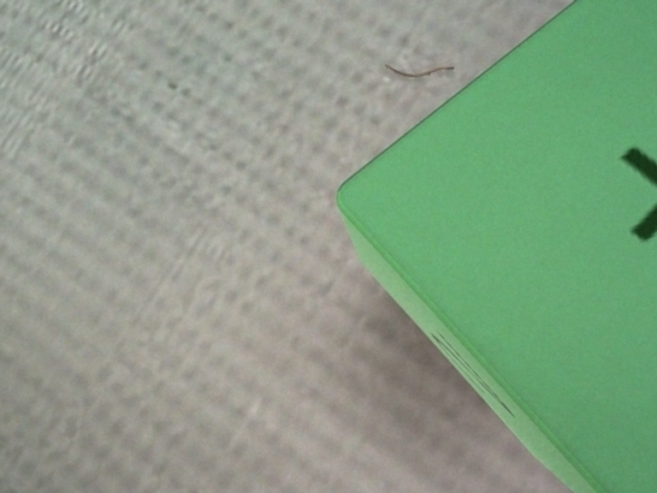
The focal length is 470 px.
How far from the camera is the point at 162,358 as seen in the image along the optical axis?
18.5cm

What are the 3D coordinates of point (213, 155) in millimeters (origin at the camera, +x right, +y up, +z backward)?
(-48, 38, -196)

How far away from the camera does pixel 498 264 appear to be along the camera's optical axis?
0.202 feet

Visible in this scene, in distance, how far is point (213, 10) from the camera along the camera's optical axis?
8.14 inches

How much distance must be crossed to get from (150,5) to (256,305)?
143 mm

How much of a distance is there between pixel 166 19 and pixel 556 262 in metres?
0.206

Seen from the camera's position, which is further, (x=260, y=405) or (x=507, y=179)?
(x=260, y=405)

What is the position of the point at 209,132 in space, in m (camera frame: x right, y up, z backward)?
(-0.050, 0.048, -0.198)

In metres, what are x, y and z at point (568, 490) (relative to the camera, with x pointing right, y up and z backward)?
(0.082, -0.084, -0.162)

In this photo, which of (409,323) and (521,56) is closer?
(521,56)

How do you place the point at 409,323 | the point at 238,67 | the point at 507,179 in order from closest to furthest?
the point at 507,179 → the point at 409,323 → the point at 238,67

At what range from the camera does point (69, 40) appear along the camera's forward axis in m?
0.213

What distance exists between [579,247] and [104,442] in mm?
186

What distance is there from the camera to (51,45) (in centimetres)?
21.3

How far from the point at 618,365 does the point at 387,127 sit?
146mm

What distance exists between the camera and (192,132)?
0.652ft

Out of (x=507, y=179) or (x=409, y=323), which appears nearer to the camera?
(x=507, y=179)

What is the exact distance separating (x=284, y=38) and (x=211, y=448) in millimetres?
168

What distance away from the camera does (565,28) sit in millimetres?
66

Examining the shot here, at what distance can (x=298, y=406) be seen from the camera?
0.579 ft

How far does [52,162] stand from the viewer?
0.670 feet

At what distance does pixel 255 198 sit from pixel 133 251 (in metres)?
0.055

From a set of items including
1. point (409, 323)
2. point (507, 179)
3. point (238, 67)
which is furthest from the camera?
point (238, 67)
